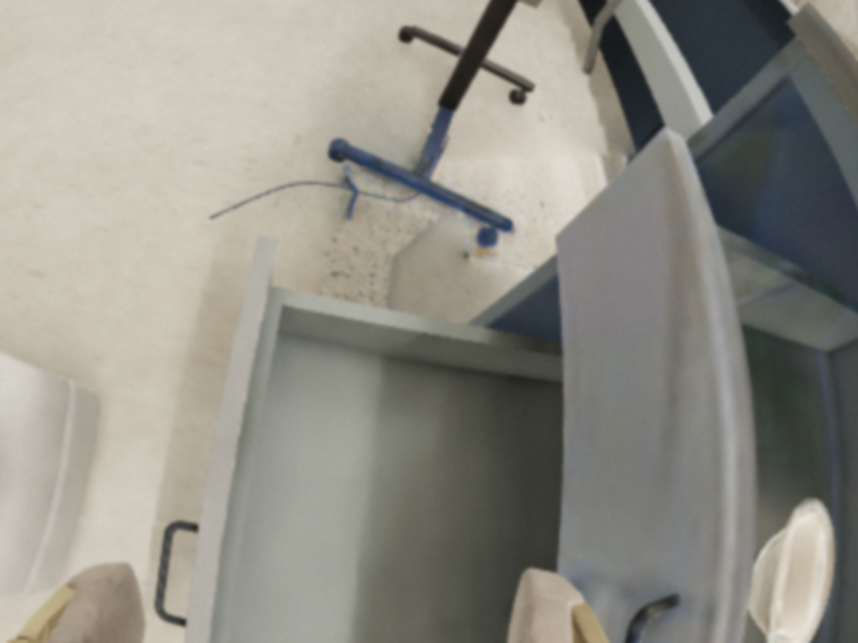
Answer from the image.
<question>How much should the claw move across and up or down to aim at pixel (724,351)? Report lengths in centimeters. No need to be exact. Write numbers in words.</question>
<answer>eighteen centimetres right / five centimetres up</answer>
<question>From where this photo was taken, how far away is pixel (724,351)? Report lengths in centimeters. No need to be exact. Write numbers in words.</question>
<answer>seventeen centimetres</answer>
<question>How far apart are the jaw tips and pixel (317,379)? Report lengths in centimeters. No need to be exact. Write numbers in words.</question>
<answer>thirty-eight centimetres</answer>
